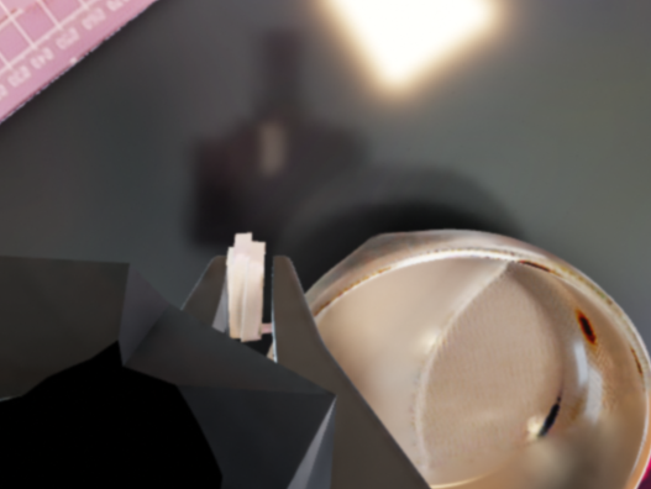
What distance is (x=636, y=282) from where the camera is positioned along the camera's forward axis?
0.23m

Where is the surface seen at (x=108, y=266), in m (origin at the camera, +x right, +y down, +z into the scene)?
(-0.006, 0.001, 0.019)

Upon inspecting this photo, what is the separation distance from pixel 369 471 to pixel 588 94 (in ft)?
0.54

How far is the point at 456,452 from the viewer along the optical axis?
221 mm

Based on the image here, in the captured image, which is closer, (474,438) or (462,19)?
(462,19)

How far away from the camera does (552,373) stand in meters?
0.21

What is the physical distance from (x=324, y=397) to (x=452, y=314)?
190mm

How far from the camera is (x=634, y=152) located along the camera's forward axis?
213mm

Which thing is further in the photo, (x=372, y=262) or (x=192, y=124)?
(x=192, y=124)

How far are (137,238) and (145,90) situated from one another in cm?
4.9

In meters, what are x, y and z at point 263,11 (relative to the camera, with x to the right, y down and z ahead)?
(-0.018, -0.070, 0.193)

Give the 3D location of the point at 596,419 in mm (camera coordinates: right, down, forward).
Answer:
(81, 52, 207)

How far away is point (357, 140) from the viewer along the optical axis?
0.681ft

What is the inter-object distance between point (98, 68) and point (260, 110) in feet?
0.17

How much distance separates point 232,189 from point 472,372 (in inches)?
3.73

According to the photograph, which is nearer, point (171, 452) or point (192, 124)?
point (171, 452)

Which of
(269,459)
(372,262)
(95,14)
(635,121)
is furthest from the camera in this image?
(635,121)

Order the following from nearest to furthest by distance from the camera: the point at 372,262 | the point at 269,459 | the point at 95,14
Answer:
1. the point at 269,459
2. the point at 372,262
3. the point at 95,14

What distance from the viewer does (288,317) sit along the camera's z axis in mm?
112

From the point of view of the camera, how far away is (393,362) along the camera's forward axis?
21.0 cm

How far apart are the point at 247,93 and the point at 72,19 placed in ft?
0.18

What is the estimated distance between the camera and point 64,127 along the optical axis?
202 millimetres

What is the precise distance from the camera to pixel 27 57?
0.19 meters
